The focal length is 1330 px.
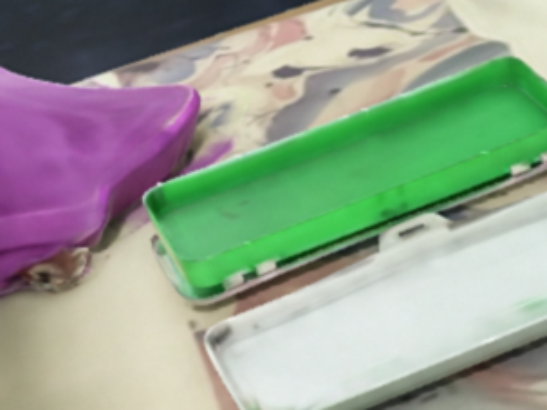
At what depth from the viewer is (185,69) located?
81.8cm

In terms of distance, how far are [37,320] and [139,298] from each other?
0.05 m

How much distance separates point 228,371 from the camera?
0.56m

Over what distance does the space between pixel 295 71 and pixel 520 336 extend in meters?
0.30

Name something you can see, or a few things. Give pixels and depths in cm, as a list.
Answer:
- white pencil case lid [412, 286]: 57.0 cm
- green plastic case [468, 129]: 65.7 cm

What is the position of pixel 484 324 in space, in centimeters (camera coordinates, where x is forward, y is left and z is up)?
(54.0, -8.4, -4.8)

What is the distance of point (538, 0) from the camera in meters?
0.78

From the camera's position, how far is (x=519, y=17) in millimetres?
772

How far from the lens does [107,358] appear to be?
58.6 centimetres

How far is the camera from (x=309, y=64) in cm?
78.4

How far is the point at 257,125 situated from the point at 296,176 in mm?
91

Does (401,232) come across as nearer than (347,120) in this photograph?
Yes

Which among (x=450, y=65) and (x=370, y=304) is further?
(x=450, y=65)

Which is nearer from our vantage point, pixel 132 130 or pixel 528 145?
pixel 528 145

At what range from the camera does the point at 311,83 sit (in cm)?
76.3

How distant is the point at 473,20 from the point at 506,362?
1.007 feet

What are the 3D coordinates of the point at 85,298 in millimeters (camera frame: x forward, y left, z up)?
(630, 89, -45)

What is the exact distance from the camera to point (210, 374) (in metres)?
0.56
